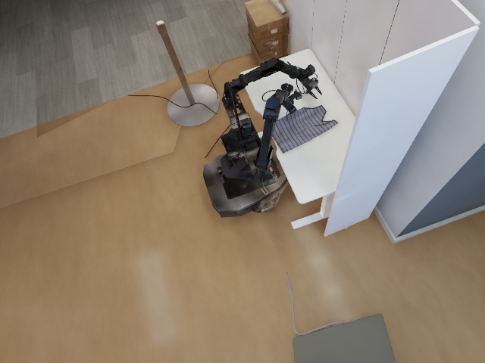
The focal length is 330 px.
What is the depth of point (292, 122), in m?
2.230
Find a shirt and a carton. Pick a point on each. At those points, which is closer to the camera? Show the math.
Shirt: pixel (311, 119), depth: about 225.3 cm
Carton: pixel (268, 11), depth: about 302.7 cm
Comparison: 225.3 < 302.7
Closer to the camera: shirt
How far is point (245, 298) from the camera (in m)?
2.512
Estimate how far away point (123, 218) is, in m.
2.968
